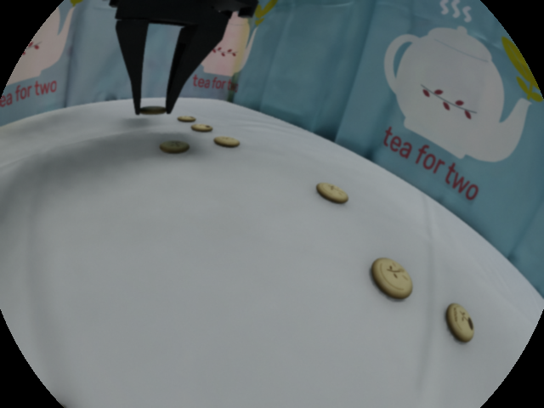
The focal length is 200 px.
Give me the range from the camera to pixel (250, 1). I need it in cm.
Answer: 8.1
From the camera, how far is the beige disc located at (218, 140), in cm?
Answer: 16.9
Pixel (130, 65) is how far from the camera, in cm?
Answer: 8.1
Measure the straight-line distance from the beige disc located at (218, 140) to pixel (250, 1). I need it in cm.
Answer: 11.9
